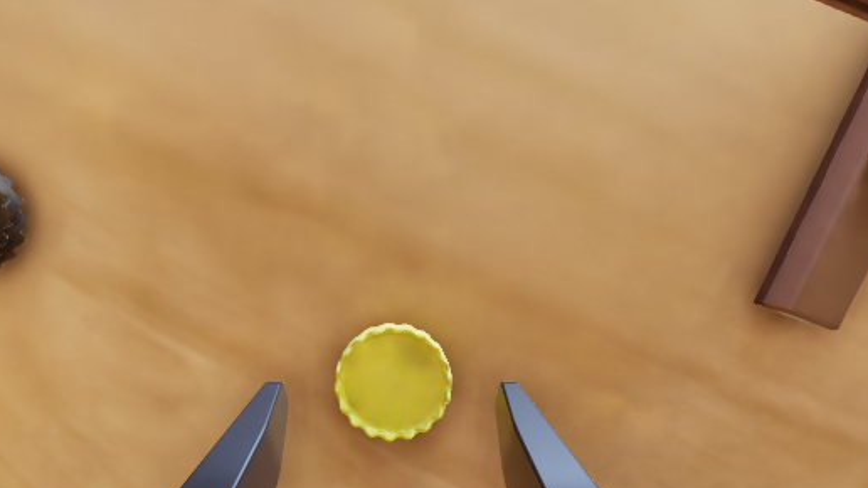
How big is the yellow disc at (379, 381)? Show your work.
Real span ≈ 3.2 cm
Edges: (334, 381), (452, 381)
Apparent span = 452 - 334 = 118 px
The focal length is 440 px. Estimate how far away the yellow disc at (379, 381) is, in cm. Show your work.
Distance = focal length × real span / apparent span = 440 × 3.2 / 118 = 11.9 cm
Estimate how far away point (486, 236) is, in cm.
12.1
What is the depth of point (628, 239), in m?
0.121
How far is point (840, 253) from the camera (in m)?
0.109
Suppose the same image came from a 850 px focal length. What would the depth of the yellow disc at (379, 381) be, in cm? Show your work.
Distance = focal length × real span / apparent span = 850 × 3.2 / 118 = 23.1 cm
